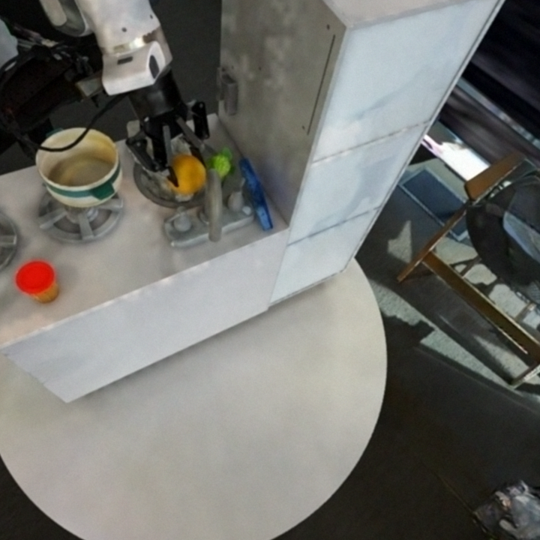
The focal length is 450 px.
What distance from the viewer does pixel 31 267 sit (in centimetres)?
65.0

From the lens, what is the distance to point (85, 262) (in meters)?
0.72

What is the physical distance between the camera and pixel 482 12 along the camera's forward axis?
576 mm

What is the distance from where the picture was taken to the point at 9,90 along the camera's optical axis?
124.7cm

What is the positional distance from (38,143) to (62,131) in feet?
2.87

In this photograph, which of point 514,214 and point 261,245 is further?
point 514,214

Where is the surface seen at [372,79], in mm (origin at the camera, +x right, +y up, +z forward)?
(131, 244, 577)

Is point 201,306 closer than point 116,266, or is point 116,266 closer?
point 116,266

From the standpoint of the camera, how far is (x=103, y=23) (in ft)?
1.85

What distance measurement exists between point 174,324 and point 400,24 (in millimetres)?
650

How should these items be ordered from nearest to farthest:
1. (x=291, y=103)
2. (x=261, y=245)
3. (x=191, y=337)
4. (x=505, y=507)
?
(x=291, y=103)
(x=261, y=245)
(x=191, y=337)
(x=505, y=507)

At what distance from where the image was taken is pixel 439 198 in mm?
2426

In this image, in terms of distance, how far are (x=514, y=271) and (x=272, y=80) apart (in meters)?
1.50

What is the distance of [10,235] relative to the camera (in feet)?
2.29

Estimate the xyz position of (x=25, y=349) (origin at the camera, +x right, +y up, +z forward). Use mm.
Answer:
(-375, -121, 690)

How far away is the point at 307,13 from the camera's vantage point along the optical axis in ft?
1.70

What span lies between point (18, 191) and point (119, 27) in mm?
355
